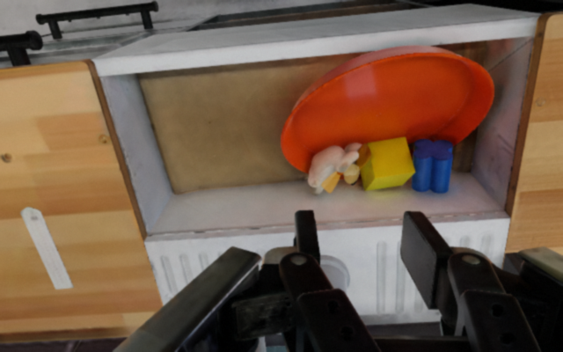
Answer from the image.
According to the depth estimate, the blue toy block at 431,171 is 385 mm from the camera.
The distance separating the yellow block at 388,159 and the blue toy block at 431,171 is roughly 42 mm.
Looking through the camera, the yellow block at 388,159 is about 391 mm away.
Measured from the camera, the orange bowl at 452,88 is 342 mm away.
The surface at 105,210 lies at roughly 352 mm from the camera.
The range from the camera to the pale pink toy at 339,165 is 381 mm.
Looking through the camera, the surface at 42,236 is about 366 mm away.
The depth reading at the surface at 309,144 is 394 mm.
